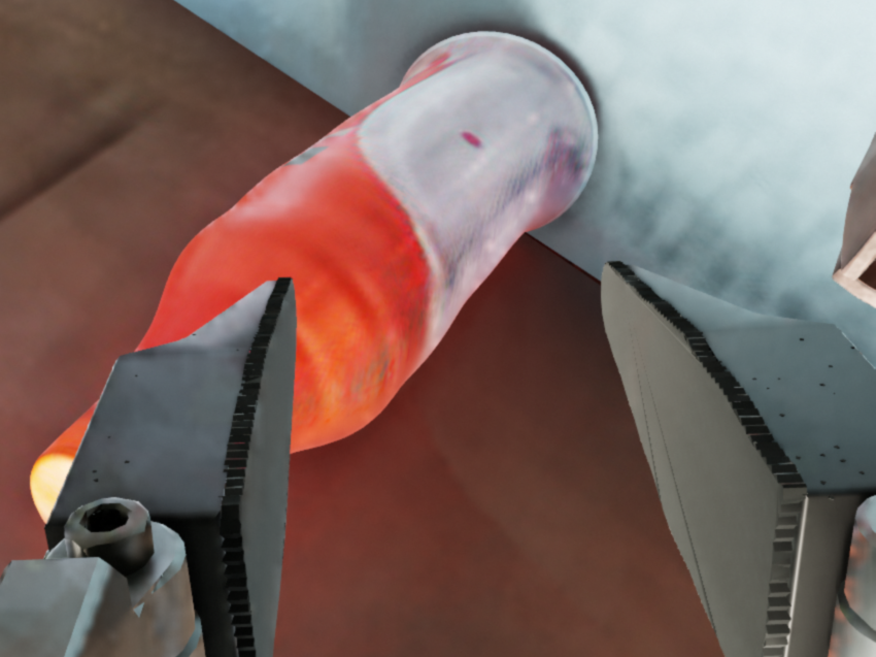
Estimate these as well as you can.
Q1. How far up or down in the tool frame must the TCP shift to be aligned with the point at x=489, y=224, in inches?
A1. The up/down offset of the point at x=489, y=224 from the tool axis, in the gripper frame, is 3.4 inches down.

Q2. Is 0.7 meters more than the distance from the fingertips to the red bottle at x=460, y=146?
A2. Yes.

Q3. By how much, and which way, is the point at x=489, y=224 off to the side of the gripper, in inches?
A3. For the point at x=489, y=224: 1.5 inches to the right.

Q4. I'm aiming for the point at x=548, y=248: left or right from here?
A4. The answer is right.

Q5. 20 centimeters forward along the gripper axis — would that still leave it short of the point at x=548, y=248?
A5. Yes.

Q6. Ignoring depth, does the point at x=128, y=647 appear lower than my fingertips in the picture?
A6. Yes.

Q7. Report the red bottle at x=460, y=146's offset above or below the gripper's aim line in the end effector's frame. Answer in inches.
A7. The up/down move of the end effector in its own frame that lines it up with the red bottle at x=460, y=146 is 2.4 inches down.

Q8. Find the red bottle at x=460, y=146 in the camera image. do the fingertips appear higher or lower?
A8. In the camera image, the fingertips appear lower than the red bottle at x=460, y=146.

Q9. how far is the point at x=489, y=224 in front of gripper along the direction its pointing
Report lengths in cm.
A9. About 27.1 centimeters along the axis.

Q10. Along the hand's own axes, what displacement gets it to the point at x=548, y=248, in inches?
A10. The hand-frame displacement from the fingertips to the point at x=548, y=248 is 3.2 inches to the right, 5.4 inches down and 15.0 inches forward.

